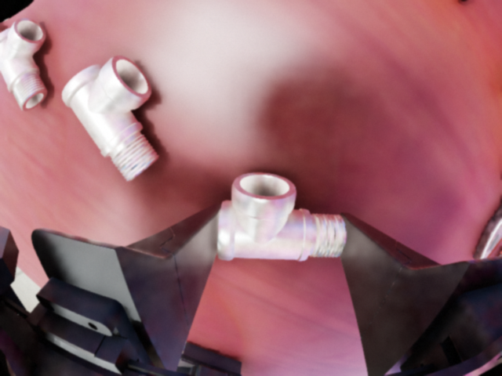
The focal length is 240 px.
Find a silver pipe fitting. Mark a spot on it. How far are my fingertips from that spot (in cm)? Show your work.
Where the fingertips would meet: pixel (277, 219), depth ≈ 11.1 cm
Silver pipe fitting: pixel (269, 227), depth ≈ 8.9 cm
Forward = object depth - fingertip depth = 8.9 - 11.1 = -2.2 cm
Right of the fingertips ≈ -0.5 cm
Down from the fingertips ≈ 0.0 cm
Distance = √(forward² + right² + down²) = √((-2.2)² + (-0.5)² + 0.0²) = 2.3 cm
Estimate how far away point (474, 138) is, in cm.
9.3
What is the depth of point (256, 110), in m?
0.10
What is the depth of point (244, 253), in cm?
9.4
